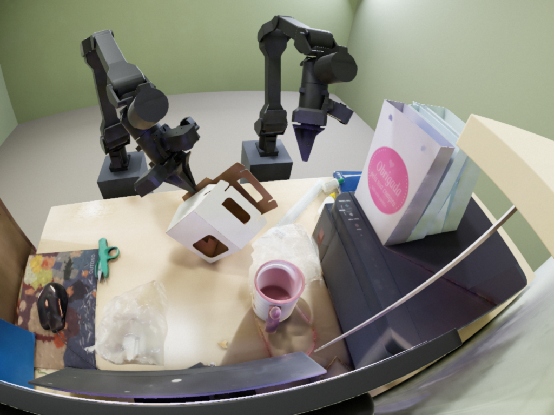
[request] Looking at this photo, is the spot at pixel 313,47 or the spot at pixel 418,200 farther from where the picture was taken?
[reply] The spot at pixel 313,47
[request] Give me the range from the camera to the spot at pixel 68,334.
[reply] About 0.357 m
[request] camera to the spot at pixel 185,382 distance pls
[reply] About 0.294 m
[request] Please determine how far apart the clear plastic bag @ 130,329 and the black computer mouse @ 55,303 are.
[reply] About 0.194 m
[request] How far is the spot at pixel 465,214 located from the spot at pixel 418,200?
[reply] About 0.305 m
